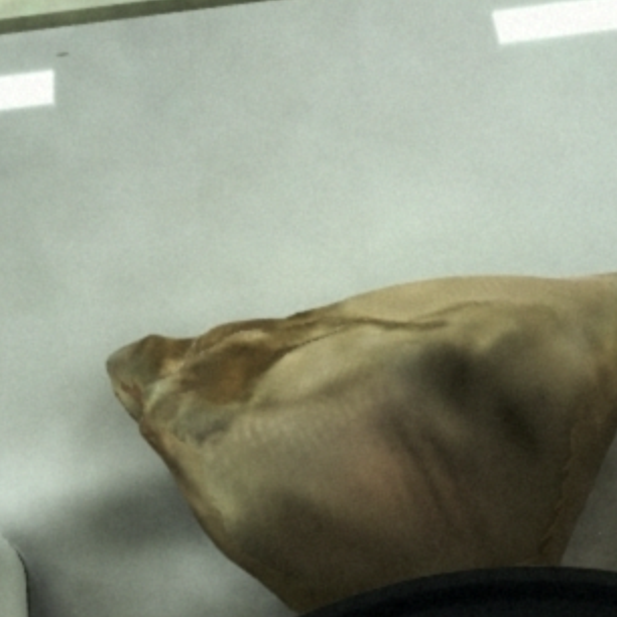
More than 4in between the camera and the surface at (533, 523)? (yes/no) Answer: yes
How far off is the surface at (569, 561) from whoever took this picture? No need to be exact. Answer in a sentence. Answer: From where the picture was taken, the surface at (569, 561) is about 11in away.
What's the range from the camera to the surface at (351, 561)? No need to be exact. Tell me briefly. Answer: The surface at (351, 561) appears at a camera distance of 10in.
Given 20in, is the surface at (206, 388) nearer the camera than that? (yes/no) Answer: yes
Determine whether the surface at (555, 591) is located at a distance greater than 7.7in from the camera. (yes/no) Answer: no
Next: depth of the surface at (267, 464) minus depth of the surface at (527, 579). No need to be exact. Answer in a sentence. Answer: The additional distance from the camera to the surface at (267, 464), beyond the surface at (527, 579), is 5in.
